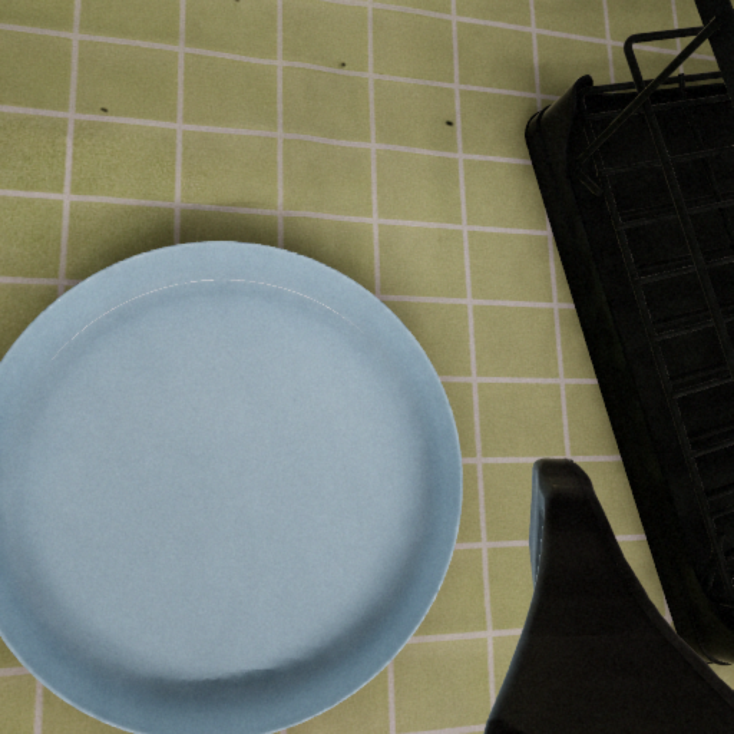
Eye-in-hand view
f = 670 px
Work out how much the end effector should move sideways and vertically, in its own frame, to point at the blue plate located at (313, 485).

left: 76 mm, down: 90 mm

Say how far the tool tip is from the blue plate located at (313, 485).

177 mm

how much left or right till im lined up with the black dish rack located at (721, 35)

right: 72 mm

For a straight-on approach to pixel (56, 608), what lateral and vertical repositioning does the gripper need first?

left: 166 mm, down: 112 mm

